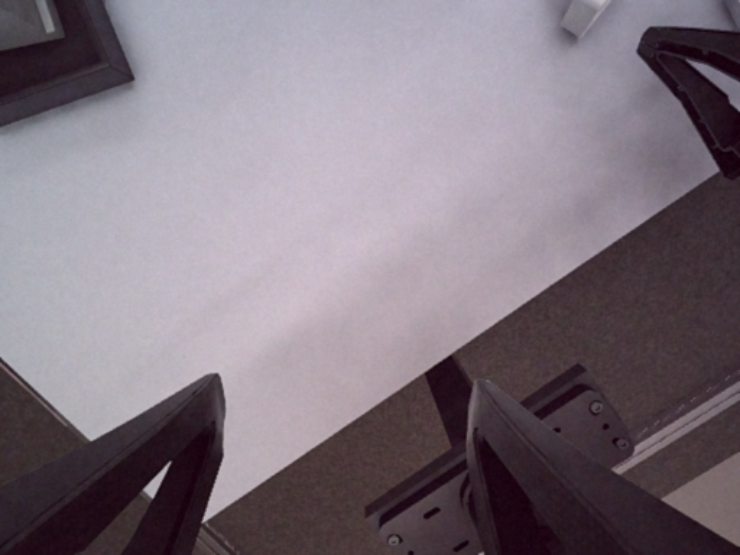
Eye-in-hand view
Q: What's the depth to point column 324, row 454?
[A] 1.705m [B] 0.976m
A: B
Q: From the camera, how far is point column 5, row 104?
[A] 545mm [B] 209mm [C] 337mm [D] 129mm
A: B
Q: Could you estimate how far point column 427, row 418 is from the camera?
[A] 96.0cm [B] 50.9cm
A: A
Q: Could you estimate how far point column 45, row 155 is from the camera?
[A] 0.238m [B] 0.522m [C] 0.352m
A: A
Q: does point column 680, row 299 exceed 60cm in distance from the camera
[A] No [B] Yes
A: B
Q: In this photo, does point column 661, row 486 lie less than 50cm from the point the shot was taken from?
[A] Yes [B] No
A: B
